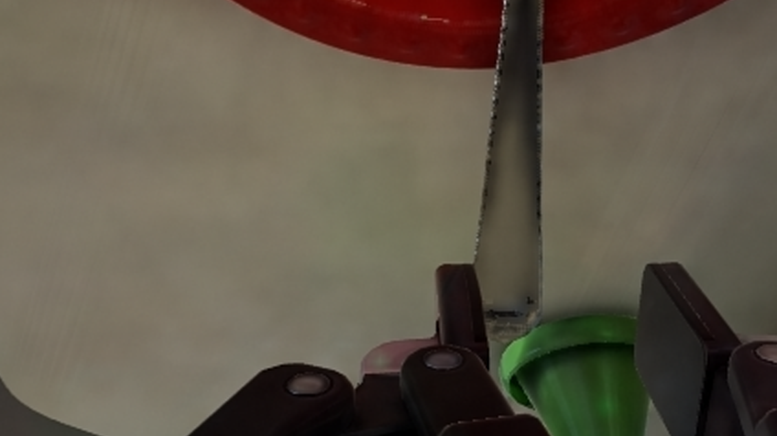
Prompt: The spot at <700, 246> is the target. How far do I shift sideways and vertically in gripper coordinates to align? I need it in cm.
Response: Go 7.9 centimetres right and 4.2 centimetres down.

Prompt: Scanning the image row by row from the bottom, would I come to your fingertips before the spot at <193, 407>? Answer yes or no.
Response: No.

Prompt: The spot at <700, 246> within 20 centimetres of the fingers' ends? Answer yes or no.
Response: yes

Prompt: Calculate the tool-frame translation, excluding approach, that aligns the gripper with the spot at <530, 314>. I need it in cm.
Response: Go 0.1 centimetres right and 1.4 centimetres down.

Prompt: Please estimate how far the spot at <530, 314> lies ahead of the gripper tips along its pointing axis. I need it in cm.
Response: Around 3.0 centimetres forward.

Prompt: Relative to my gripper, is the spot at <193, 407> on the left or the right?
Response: Going by the photo, left.

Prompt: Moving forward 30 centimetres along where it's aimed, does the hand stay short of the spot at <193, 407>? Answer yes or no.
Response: no

